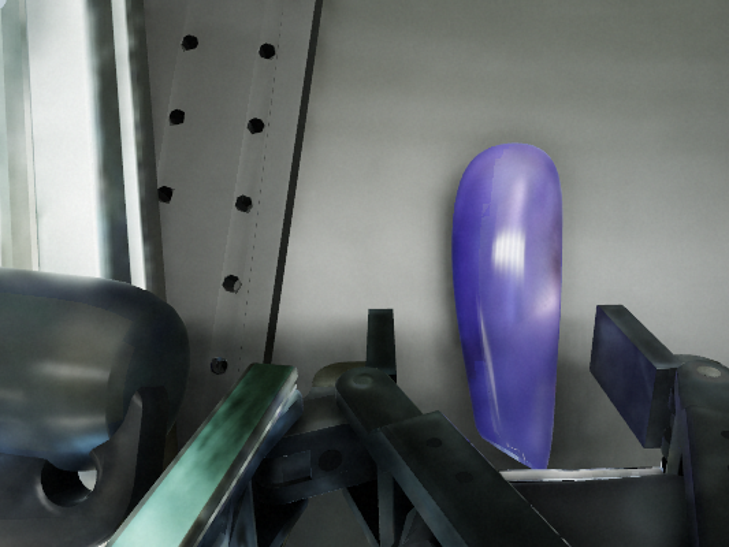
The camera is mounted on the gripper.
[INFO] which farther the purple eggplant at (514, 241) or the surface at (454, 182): The surface at (454, 182)
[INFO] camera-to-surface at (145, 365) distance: 10.8 cm
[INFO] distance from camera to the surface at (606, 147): 19.4 cm
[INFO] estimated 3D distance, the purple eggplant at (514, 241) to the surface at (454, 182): 4.0 cm
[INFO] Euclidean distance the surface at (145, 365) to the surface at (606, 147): 16.0 cm
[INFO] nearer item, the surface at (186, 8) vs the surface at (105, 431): The surface at (105, 431)
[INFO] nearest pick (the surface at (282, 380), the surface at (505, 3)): The surface at (282, 380)
